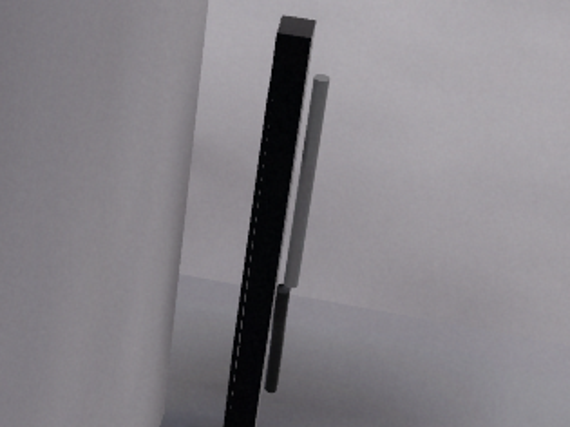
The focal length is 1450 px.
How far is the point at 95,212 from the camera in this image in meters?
0.712

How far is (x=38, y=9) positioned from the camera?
0.517m

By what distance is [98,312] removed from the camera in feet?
2.553

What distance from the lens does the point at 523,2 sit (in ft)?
7.287

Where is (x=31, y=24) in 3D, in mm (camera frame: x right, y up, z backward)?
(-90, 68, -510)

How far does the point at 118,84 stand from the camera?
71.5 centimetres

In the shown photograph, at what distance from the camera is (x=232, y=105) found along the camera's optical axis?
70.99 inches

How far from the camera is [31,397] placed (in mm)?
632

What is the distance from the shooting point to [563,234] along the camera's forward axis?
1.632m

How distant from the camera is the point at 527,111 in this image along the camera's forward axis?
1.893 meters
